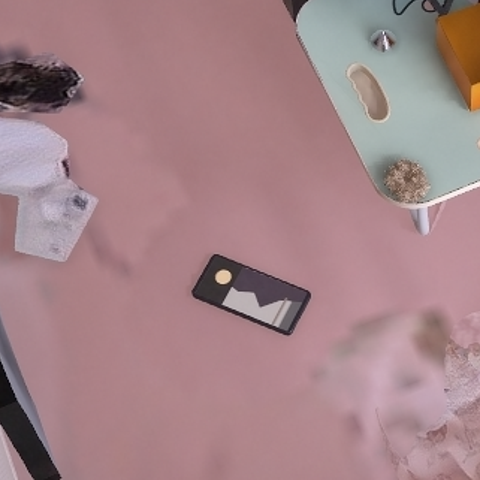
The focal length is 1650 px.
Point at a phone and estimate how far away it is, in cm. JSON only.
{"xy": [226, 278], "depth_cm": 237.7}
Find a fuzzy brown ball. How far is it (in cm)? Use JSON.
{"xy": [404, 175], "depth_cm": 230.0}
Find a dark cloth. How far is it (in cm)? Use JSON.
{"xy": [33, 84], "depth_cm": 257.9}
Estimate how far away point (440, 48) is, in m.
2.42
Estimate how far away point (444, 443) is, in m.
2.30
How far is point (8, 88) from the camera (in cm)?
257.5
